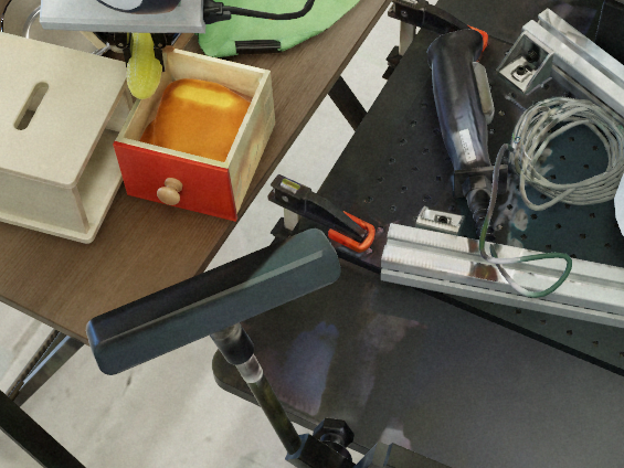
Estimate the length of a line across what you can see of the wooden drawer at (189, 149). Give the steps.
Actual span ~ 15.9 cm
Edge pixels: (175, 207), (213, 57)
Apparent span = sqrt((213 - 175)**2 + (207 - 57)**2) = 155 px
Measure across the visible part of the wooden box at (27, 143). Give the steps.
Actual span ~ 18.3 cm
Edge pixels: (8, 223), (53, 44)
Apparent span = sqrt((53 - 8)**2 + (223 - 44)**2) = 185 px
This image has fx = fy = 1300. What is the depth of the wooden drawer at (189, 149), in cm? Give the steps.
Depth = focal length * actual span / apparent span = 1300 * 15.9 / 155 = 133.4 cm
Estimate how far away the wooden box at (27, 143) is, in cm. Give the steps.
Depth = focal length * actual span / apparent span = 1300 * 18.3 / 185 = 128.6 cm
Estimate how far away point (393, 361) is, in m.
1.165
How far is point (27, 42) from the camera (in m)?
1.283
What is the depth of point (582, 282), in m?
1.172
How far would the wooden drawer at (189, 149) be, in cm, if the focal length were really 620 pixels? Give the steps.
Depth = focal length * actual span / apparent span = 620 * 15.9 / 155 = 63.6 cm
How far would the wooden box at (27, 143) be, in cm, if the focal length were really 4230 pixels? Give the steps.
Depth = focal length * actual span / apparent span = 4230 * 18.3 / 185 = 418.4 cm
